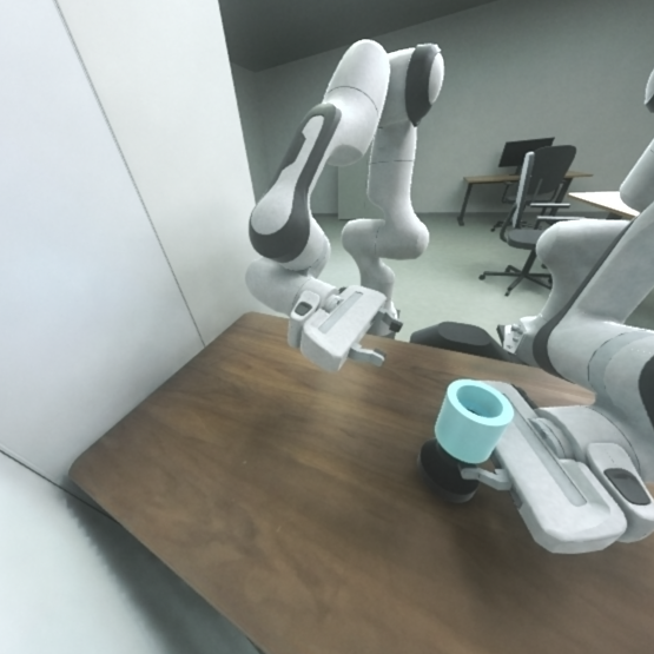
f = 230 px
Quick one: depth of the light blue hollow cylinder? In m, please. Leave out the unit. 0.257
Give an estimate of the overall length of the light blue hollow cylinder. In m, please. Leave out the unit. 0.100
